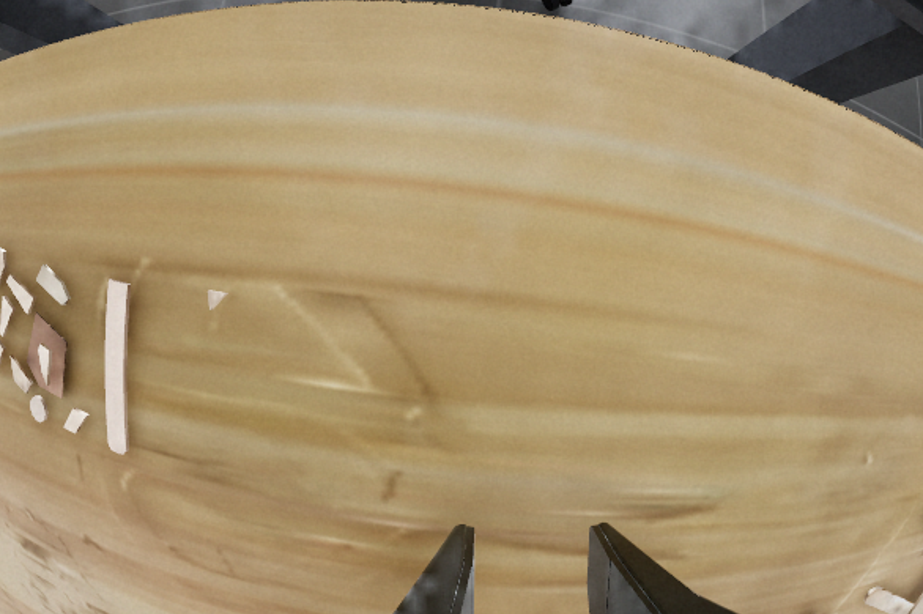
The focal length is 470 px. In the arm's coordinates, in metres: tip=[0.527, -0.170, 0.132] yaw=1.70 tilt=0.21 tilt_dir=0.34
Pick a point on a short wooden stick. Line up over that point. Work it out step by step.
Short wooden stick: at (117, 443)
Spot straight below the gripper: (506, 464)
Error right in the picture ≈ -0.123 m
Error up in the picture ≈ 0.001 m
Picture right, in the arm's axes = (cos(yaw), sin(yaw)) = (cos(1.70), sin(1.70)) = (-0.129, 0.992)
Picture up, in the arm's axes = (-sin(yaw), cos(yaw)) = (-0.992, -0.129)
Move = error right × picture right + error up × picture up = -0.123 × (-0.129, 0.992) + 0.001 × (-0.992, -0.129) = (0.015, -0.122) m
Target = tip + move = (0.527, -0.170) + (0.015, -0.122) = (0.542, -0.292) m
Distance to move = √(0.015² + (-0.122)²) = 0.123 m
Lined up to begin with (within 0.02 m)? 0.123 ≥ 0.02, so no
